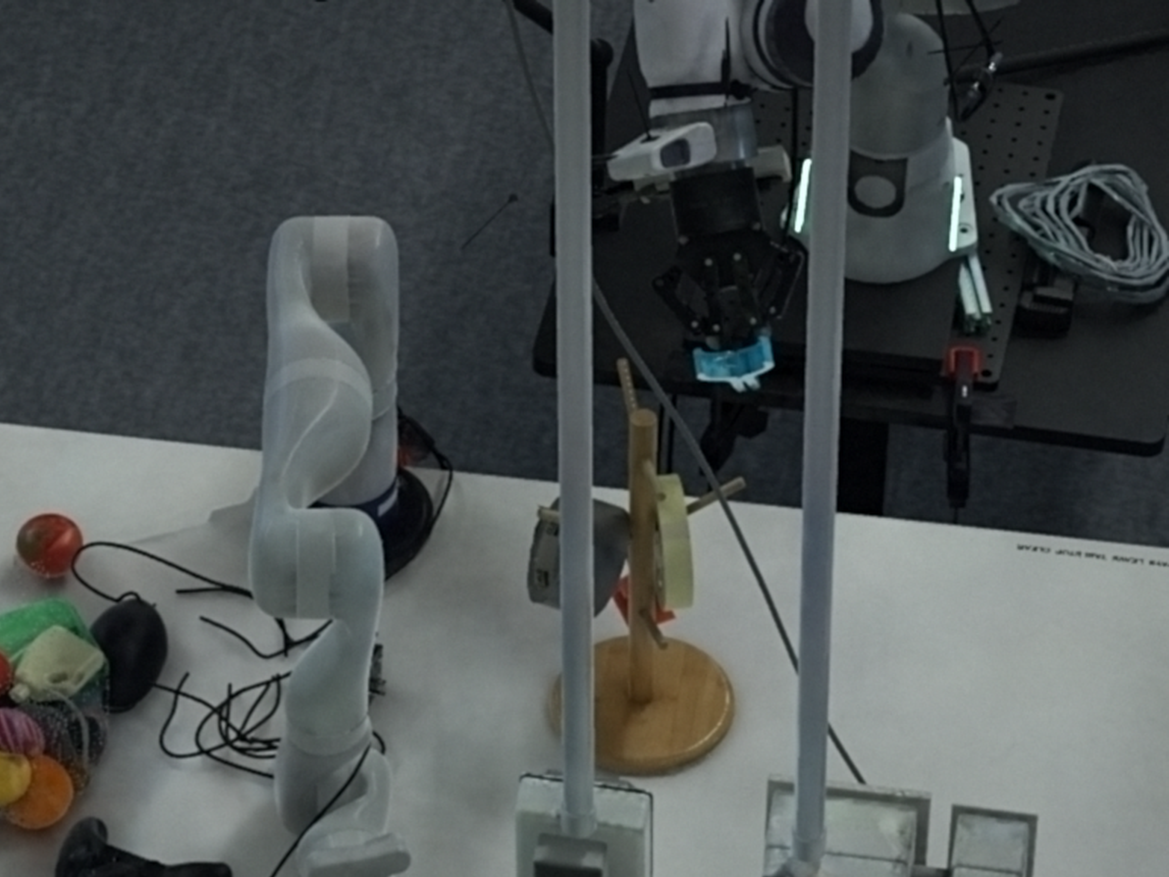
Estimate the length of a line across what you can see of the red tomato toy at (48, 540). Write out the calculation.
Real size ≈ 5.9 cm
Edges: (33, 572), (62, 515)
Size in the image = sqrt((62 - 33)^2 + (572 - 515)^2) = 64 px
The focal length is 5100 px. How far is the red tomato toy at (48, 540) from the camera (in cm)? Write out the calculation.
Depth = focal length * real size / size in the image = 5100 * 5.9 / 64 = 470.2 cm
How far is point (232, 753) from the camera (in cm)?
452.2
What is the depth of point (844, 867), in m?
3.907
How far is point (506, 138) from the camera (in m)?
6.265
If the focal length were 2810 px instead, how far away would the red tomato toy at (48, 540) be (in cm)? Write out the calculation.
Depth = focal length * real size / size in the image = 2810 * 5.9 / 64 = 259.0 cm
